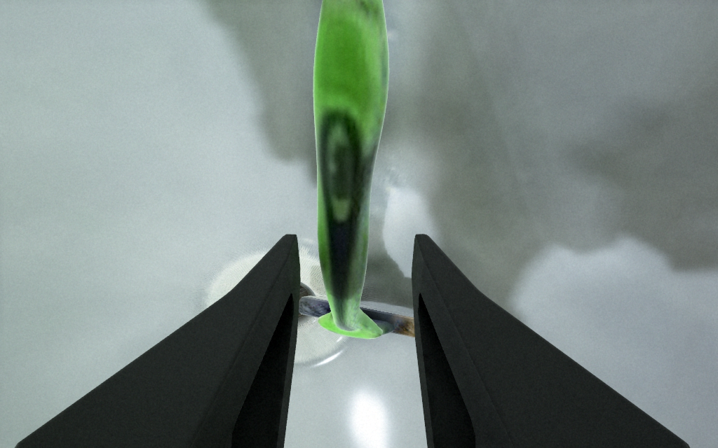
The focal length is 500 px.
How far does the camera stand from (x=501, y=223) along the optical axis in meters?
0.137

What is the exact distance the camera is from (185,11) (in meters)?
0.090

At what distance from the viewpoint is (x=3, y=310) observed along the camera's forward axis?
133mm

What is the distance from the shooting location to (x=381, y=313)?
0.160 metres

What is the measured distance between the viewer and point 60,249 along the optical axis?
5.13 inches

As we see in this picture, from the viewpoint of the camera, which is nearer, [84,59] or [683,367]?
[84,59]

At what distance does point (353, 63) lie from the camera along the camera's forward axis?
0.085m

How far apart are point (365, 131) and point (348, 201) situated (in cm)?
1.8

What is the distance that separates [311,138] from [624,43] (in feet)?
0.230

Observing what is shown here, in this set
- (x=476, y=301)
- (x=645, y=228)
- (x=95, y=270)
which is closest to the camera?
(x=476, y=301)

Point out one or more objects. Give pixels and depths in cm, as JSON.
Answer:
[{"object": "green razor", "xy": [361, 103], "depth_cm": 8.9}]

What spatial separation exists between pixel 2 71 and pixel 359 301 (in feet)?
0.292

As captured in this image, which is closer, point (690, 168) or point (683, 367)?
point (690, 168)

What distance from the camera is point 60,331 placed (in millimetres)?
148

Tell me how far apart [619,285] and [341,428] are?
0.125m

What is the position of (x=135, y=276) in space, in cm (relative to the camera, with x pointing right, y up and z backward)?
(-6.7, -1.6, -15.2)

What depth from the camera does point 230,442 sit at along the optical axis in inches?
2.73

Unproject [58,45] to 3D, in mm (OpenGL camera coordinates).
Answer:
(-53, 32, -89)
